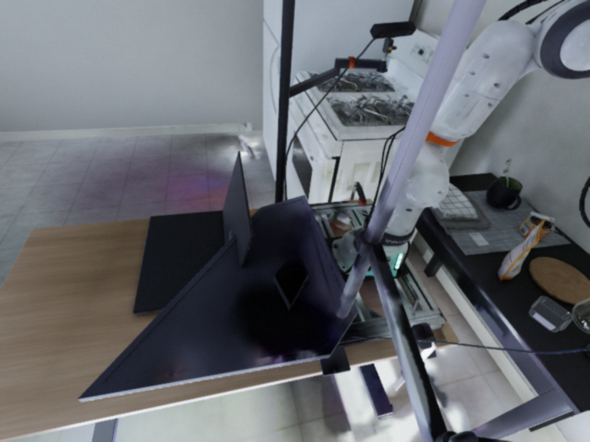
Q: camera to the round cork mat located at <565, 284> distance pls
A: Approximately 37.3 in.
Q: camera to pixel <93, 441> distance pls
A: Approximately 42.4 in.
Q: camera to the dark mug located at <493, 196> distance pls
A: Approximately 46.6 in.
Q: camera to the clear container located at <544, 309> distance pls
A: Approximately 34.7 in.
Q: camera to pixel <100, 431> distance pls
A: Approximately 43.3 in.
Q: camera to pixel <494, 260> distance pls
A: Approximately 39.8 in.
